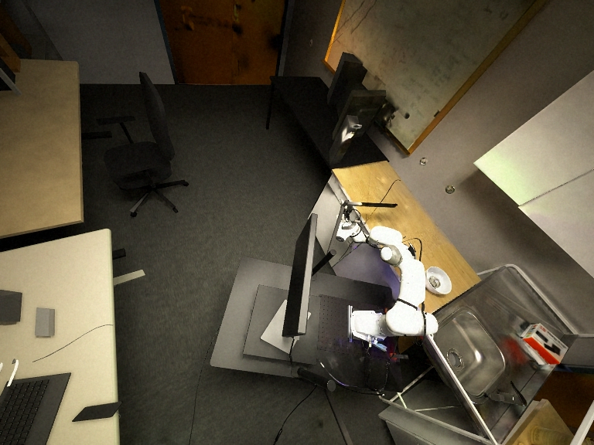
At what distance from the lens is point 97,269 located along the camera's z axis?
1128 millimetres

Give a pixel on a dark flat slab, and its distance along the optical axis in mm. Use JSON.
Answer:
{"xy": [102, 409], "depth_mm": 870}

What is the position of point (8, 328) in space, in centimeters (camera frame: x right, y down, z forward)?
(-132.7, 48.8, 93.2)

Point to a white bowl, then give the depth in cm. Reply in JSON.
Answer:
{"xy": [445, 287], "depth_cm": 134.2}

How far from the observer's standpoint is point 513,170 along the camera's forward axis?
48.84 inches

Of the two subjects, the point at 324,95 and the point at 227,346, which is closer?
the point at 227,346

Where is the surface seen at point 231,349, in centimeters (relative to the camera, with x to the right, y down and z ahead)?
(-34.5, 67.1, 107.0)

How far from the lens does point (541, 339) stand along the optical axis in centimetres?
126.7

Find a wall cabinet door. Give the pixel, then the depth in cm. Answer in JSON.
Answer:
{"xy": [516, 170], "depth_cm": 123.2}

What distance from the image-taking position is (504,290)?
1506 millimetres

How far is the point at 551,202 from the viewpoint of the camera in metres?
1.144

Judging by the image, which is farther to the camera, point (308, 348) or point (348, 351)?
point (348, 351)

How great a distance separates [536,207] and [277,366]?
1750mm

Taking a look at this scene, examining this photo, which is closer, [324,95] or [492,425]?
[492,425]

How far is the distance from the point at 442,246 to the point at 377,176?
76.7cm

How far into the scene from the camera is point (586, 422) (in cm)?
87.0

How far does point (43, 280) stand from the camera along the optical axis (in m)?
1.049

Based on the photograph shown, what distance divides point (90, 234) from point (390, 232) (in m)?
1.743

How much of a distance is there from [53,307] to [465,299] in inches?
93.86

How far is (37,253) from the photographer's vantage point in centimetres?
110.0

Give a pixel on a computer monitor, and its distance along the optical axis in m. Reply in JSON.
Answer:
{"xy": [292, 327], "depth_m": 0.732}
